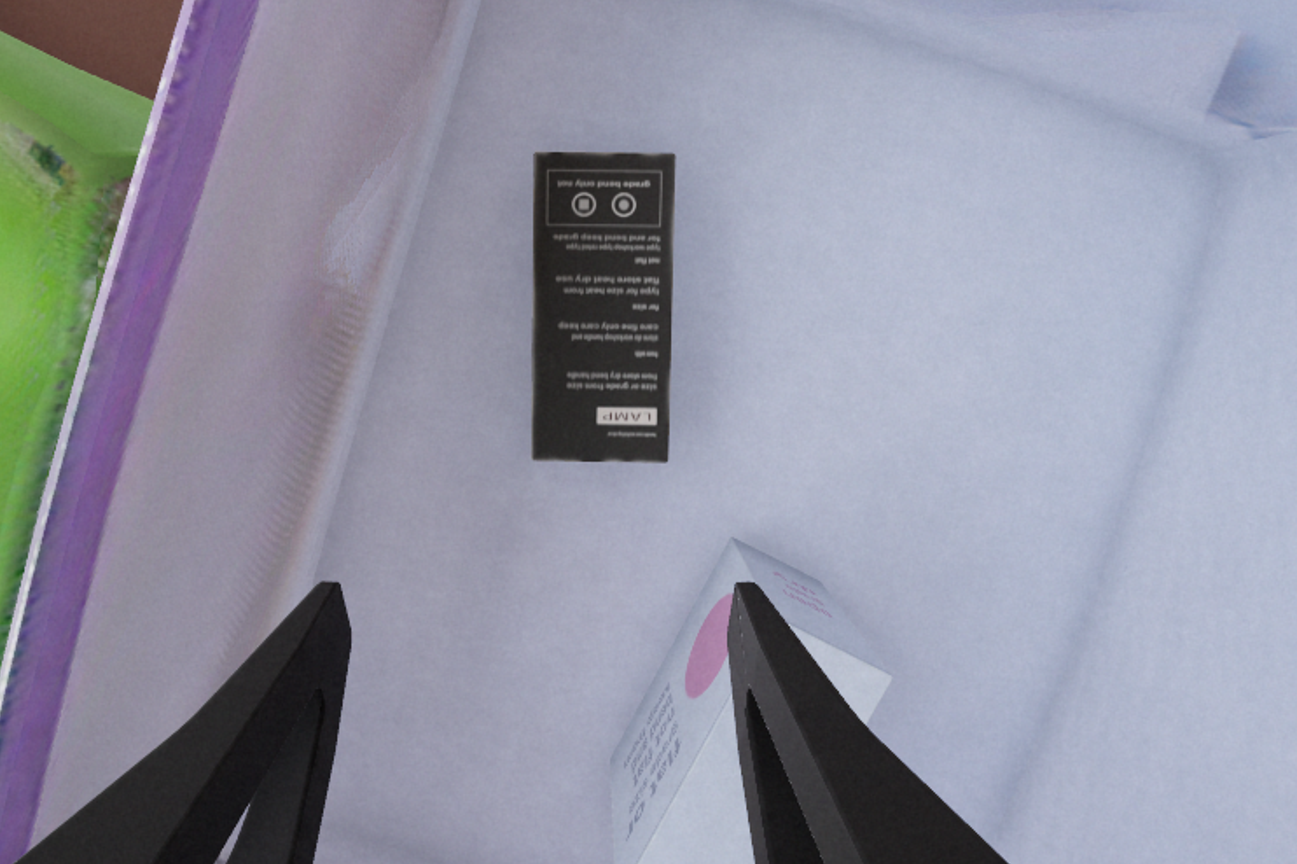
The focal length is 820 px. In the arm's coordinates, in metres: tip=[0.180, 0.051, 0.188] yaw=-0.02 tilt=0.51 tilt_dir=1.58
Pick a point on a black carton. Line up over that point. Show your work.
Black carton: at (602, 289)
Going straight down, the gripper lands at: (563, 439)
Gap right in the picture ≈ 0.012 m
Gap up in the picture ≈ 0.048 m
Picture right, in the arm's axes = (cos(yaw), sin(yaw)) = (cos(-0.02), sin(-0.02)) = (1.000, -0.020)
Picture up, in the arm's axes = (-sin(yaw), cos(yaw)) = (0.020, 1.000)
Move = gap right * picture right + gap up * picture up = 0.012 * (1.000, -0.020) + 0.048 * (0.020, 1.000) = (0.013, 0.048) m
Goal = tip + move = (0.180, 0.051) + (0.013, 0.048) = (0.193, 0.099) m
Distance to move = sqrt(0.013^2 + 0.048^2) = 0.050 m
Lined up to begin with (within 0.02 m)? 0.050 >= 0.02, so no
